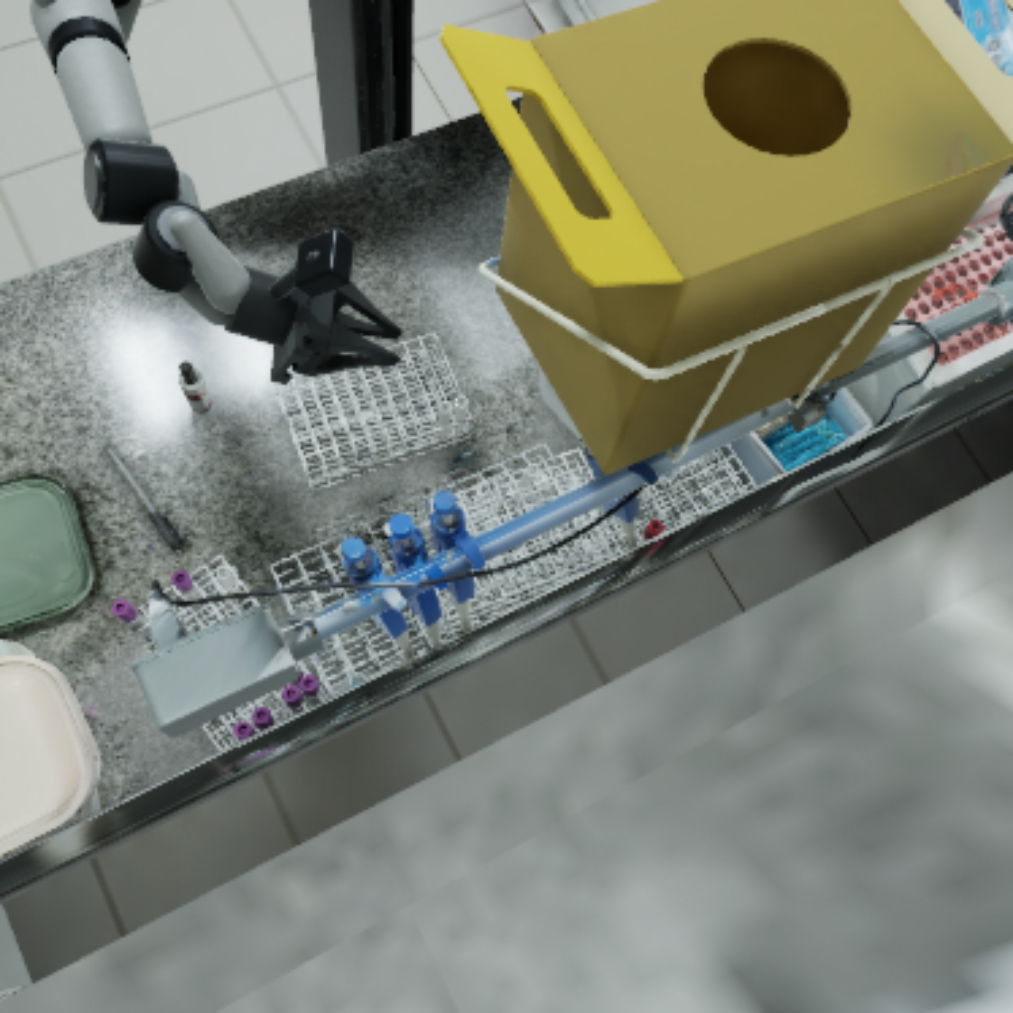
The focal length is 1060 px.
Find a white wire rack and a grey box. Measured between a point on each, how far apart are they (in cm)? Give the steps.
White wire rack: pixel (304, 421), depth ≈ 110.6 cm
Grey box: pixel (258, 659), depth ≈ 71.2 cm
Gap across the image ≈ 21.1 cm
Depth gap = 110.6 - 71.2 = 39.4 cm
Total distance = √(gap across the image² + depth gap²) = √(21.1² + 39.4²) = 44.7 cm
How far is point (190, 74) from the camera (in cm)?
226.8
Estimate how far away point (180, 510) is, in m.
1.065
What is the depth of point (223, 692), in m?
0.702
